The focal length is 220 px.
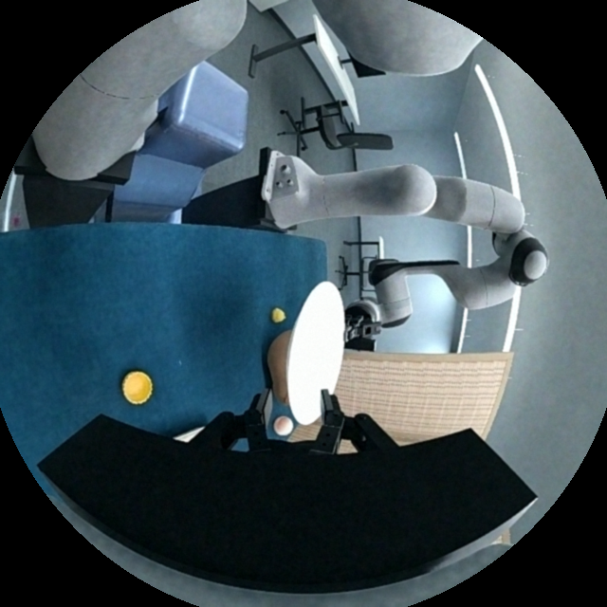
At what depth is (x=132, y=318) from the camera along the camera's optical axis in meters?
0.243

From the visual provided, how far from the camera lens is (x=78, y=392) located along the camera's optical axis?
15.7cm

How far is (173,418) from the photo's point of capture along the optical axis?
11.70 inches

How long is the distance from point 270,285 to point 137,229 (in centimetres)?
37.1

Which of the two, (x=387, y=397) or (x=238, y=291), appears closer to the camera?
(x=238, y=291)

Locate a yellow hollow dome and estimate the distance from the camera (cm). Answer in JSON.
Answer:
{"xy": [139, 387], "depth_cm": 24.4}

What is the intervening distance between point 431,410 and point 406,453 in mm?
1216

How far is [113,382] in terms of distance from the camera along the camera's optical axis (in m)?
0.208

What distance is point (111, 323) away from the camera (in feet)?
0.698

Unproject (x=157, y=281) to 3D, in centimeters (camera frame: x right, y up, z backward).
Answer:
(-21.8, 3.3, -28.1)

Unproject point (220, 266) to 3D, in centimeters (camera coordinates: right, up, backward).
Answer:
(-16.1, 7.1, -40.4)

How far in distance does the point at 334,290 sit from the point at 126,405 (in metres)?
0.359

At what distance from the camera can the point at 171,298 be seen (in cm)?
30.6

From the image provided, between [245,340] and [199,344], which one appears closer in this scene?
[199,344]

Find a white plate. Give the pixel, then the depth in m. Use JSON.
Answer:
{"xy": [321, 340], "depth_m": 0.337}

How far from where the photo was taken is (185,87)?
0.210 meters

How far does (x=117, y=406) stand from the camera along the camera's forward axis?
20.8cm

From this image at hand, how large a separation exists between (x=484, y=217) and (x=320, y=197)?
1.229 ft

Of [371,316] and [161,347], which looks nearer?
[161,347]
